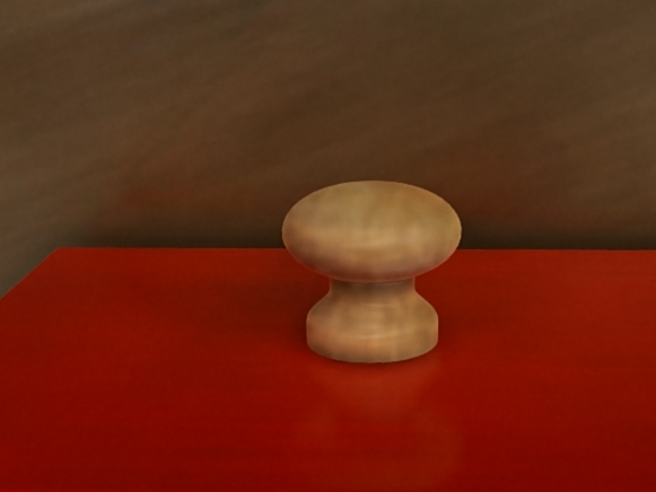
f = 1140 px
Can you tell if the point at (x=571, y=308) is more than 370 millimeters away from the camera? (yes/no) No
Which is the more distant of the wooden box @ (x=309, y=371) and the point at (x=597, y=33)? point at (x=597, y=33)
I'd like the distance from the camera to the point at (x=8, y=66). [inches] 8.0
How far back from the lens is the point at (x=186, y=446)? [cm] 12.3
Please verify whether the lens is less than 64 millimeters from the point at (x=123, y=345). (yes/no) No
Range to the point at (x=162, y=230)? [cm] 20.8
